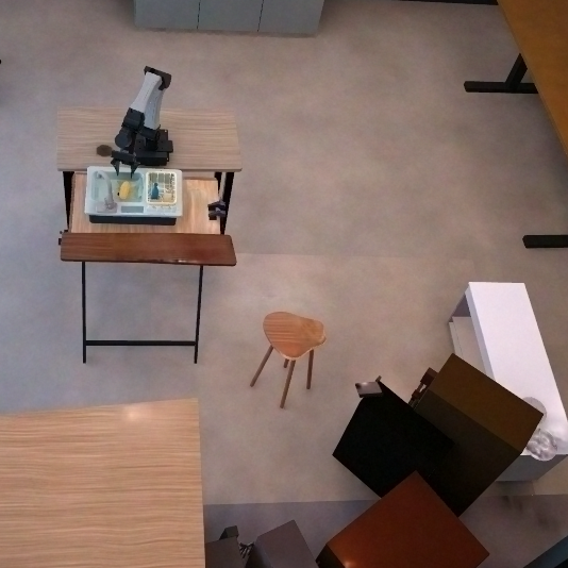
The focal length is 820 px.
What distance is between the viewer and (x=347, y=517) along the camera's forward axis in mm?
3637

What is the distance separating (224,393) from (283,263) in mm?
844

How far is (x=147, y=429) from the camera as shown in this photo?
2.993m

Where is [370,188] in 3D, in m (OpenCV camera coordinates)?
(0.509, -0.559, 4.786)

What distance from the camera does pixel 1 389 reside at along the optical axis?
371.4 cm

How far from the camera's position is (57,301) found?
402.1cm

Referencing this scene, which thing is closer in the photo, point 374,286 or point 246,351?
point 246,351

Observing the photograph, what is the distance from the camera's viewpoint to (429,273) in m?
4.494

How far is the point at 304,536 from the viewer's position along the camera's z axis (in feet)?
11.672

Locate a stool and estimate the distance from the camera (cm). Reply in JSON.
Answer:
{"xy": [290, 346], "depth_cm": 354.0}

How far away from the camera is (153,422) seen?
9.878 feet

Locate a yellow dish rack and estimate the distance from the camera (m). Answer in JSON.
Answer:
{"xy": [156, 202], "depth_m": 3.456}

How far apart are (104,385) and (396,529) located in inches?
58.65

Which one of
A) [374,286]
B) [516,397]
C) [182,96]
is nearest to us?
[516,397]

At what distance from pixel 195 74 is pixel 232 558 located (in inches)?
121.97

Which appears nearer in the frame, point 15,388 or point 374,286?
point 15,388

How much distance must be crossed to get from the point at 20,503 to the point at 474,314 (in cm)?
224.9

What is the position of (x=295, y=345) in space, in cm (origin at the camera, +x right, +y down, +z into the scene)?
(4.8, 26.5, 354.6)

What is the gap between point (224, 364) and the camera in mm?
3972
